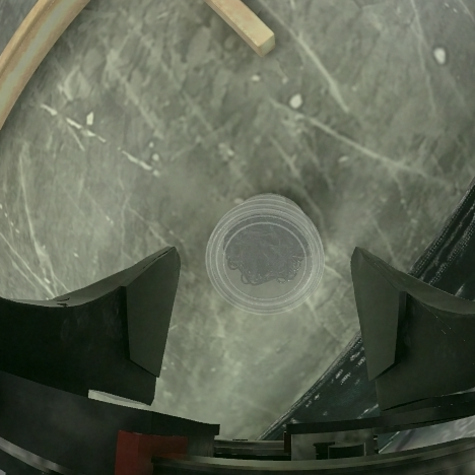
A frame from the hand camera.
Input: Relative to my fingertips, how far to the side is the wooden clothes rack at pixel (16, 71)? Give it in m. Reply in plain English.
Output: Taken left-right from the claw, the wooden clothes rack at pixel (16, 71) is located 0.170 m to the left.
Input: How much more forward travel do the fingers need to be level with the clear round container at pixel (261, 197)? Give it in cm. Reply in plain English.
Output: In the pointing direction, the distance still to close between the jaws and the clear round container at pixel (261, 197) is 4.2 cm.
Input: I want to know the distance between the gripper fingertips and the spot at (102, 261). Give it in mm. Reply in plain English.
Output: The distance from the fingertips to the spot at (102, 261) is 146 mm.
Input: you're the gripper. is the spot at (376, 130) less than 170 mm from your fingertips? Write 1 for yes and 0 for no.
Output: 1
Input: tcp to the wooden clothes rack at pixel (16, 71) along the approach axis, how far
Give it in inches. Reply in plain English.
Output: Along where the gripper points, the separation between its tips and the wooden clothes rack at pixel (16, 71) is 3.5 in.
